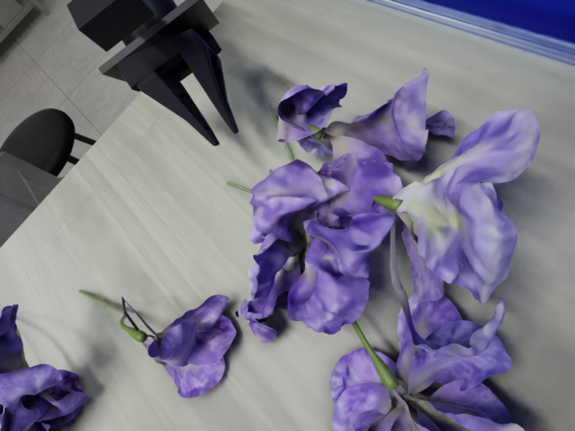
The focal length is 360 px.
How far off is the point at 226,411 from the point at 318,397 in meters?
0.09

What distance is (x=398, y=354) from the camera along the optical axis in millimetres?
283

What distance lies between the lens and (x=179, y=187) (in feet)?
1.43

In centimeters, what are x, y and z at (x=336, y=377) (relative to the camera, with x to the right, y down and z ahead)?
(3.7, 12.5, 28.0)

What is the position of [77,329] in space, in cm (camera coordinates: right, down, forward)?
(-24.0, 13.0, 41.6)

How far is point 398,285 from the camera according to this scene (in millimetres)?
222

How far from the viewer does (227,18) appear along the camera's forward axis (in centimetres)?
52.1

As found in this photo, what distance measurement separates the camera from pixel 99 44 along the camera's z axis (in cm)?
24.0

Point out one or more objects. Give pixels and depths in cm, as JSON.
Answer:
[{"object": "purple iris", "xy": [350, 186], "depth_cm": 25.5}]

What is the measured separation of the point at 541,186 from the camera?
288mm

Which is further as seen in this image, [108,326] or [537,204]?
[108,326]

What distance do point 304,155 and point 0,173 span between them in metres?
0.57

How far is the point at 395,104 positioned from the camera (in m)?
0.24

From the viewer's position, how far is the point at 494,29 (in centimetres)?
40.6

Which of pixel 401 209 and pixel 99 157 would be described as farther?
pixel 99 157

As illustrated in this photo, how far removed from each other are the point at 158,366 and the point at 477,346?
29.8cm

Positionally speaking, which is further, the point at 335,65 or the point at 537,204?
the point at 335,65

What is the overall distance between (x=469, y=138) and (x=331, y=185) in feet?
0.30
